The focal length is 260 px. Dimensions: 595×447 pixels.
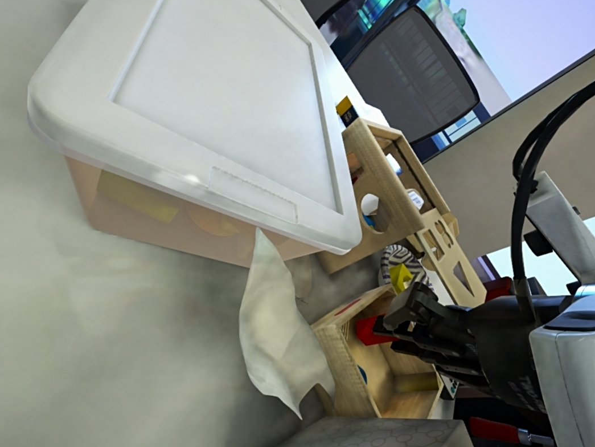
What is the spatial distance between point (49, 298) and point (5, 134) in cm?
12.6

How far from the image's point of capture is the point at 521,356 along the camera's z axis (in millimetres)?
152

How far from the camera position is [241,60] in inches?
8.98

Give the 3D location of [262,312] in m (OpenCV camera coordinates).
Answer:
(-0.024, 0.062, 0.181)

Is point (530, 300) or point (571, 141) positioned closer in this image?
point (530, 300)

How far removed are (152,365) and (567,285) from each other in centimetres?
33.2

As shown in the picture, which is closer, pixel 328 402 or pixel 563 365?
pixel 563 365

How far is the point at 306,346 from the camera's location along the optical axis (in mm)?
202

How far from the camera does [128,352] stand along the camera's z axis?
0.18 meters

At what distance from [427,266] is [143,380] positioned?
43.6 centimetres

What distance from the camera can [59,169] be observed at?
0.21m

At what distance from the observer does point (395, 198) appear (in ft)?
0.91

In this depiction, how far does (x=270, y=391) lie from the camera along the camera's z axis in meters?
0.16

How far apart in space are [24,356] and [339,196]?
0.22 metres

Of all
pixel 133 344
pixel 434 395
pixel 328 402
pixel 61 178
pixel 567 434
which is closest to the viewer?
pixel 567 434

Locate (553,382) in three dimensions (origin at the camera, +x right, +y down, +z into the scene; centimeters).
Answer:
(10.4, 6.5, 10.1)

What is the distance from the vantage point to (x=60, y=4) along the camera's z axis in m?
0.28
